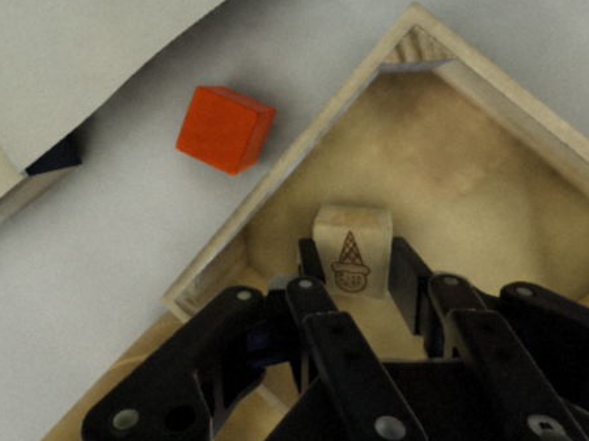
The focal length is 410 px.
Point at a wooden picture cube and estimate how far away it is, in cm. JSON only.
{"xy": [354, 230], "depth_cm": 15.6}
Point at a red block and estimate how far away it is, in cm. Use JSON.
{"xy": [244, 128], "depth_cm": 16.4}
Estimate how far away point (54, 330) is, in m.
0.25
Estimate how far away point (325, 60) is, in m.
0.18
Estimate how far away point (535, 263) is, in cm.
16.9
